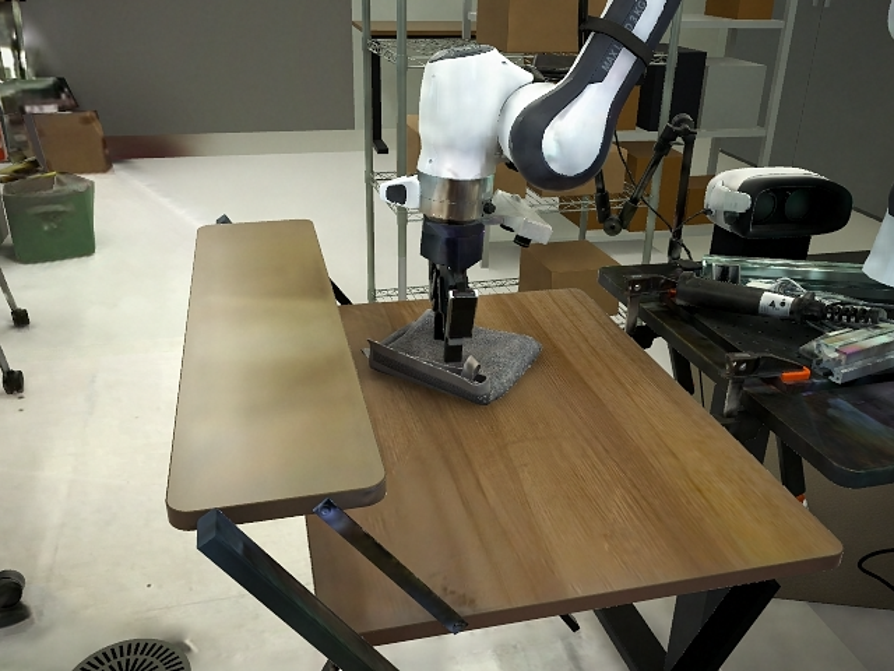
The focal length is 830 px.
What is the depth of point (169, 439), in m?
2.163
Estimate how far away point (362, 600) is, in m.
0.650
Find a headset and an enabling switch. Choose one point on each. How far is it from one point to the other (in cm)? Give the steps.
Headset: at (787, 201), depth ~ 124.9 cm
Enabling switch: at (752, 302), depth ~ 108.2 cm
Difference in the image plane ~ 19.3 cm
Depth difference = 124.9 - 108.2 = 16.7 cm
Total distance = sqrt(difference in the image plane**2 + depth difference**2) = sqrt(19.3**2 + 16.7**2) = 25.5 cm
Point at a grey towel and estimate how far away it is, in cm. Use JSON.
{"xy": [470, 378], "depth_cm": 92.6}
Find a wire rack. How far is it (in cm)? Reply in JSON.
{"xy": [516, 17], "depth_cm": 218.0}
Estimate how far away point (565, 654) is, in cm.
153.2
